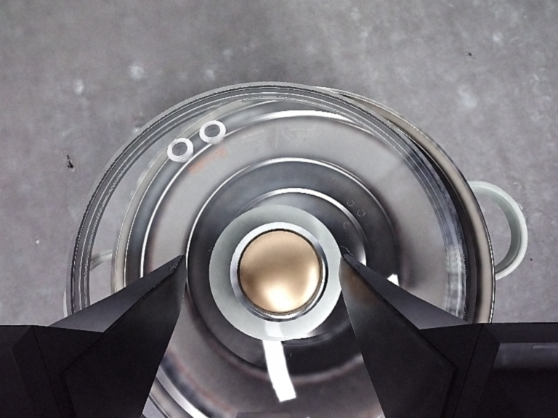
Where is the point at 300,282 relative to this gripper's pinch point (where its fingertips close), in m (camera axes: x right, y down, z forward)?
(0.015, 0.007, 0.008)

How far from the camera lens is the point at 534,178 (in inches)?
14.13

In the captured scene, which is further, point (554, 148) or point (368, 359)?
point (554, 148)

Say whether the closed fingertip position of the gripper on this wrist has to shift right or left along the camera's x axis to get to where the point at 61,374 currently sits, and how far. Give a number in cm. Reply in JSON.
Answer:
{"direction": "left", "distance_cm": 3.6}

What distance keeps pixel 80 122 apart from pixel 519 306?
0.495 m

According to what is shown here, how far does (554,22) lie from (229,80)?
0.382 m

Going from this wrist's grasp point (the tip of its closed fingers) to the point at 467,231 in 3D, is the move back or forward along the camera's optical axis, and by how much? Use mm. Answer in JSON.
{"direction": "forward", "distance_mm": 83}

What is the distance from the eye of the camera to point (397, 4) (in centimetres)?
38.5

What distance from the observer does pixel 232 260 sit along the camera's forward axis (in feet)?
0.484

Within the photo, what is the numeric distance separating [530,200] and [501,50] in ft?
0.572

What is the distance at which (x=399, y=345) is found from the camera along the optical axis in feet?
0.292

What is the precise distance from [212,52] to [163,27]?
6.3 cm

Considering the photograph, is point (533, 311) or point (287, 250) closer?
point (287, 250)

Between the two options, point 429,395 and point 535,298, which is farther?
point 535,298

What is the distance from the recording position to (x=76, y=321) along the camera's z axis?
0.269 ft

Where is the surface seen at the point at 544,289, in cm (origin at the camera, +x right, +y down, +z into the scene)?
(27.2, 8.2, 34.2)

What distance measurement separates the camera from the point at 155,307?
0.335 ft

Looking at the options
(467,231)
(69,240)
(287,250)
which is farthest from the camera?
(69,240)

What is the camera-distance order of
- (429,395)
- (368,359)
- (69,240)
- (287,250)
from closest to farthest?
(429,395)
(368,359)
(287,250)
(69,240)

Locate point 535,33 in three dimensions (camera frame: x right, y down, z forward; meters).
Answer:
(0.295, -0.203, 0.384)

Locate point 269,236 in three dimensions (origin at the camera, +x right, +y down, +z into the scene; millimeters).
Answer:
(-4, 12, 148)

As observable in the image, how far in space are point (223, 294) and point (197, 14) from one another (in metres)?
0.341

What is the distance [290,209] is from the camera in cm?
17.7

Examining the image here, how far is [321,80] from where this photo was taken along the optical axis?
1.210ft

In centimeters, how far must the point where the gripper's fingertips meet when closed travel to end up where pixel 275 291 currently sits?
1.3

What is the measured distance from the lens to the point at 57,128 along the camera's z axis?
0.353 meters

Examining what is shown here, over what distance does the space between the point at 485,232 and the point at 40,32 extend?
47.4 centimetres
